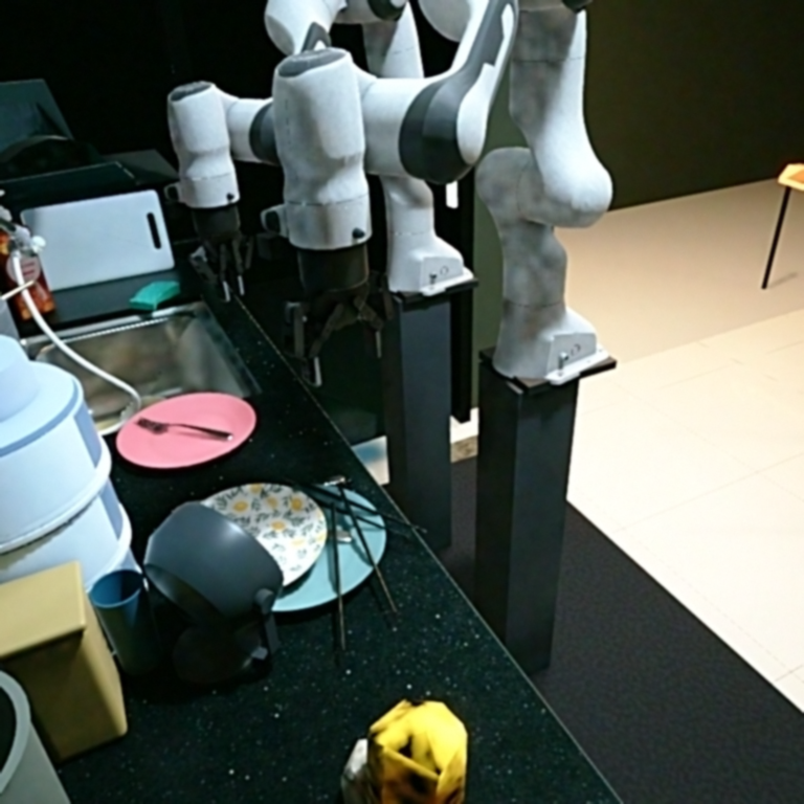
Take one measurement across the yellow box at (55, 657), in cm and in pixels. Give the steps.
Physical size ≈ 18.4 cm
Edge pixels: (27, 575), (88, 751)
Size in pixels = sqrt((88 - 27)^2 + (751 - 575)^2) = 186 px
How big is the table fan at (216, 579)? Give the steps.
Physical size ≈ 20.0 cm
Edge pixels: (192, 501), (245, 673)
Size in pixels = sqrt((245 - 192)^2 + (673 - 501)^2) = 180 px
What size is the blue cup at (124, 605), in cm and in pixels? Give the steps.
Physical size ≈ 12.0 cm
Edge pixels: (109, 572), (154, 668)
Size in pixels = sqrt((154 - 109)^2 + (668 - 572)^2) = 106 px
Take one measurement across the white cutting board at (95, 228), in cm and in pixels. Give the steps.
Physical size ≈ 20.9 cm
Edge pixels: (90, 199), (105, 280)
Size in pixels = sqrt((105 - 90)^2 + (280 - 199)^2) = 82 px
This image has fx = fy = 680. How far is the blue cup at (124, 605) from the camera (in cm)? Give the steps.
Depth = focal length * physical size / size in pixels = 680 * 12.0 / 106 = 77.0 cm
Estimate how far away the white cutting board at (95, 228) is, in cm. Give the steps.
Depth = focal length * physical size / size in pixels = 680 * 20.9 / 82 = 173.3 cm
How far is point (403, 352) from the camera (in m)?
1.693
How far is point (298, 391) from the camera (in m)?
1.270
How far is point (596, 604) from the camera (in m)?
1.883
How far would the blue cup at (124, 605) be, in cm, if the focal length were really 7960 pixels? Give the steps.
Depth = focal length * physical size / size in pixels = 7960 * 12.0 / 106 = 901.1 cm
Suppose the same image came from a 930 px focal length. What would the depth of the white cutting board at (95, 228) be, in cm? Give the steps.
Depth = focal length * physical size / size in pixels = 930 * 20.9 / 82 = 237.0 cm
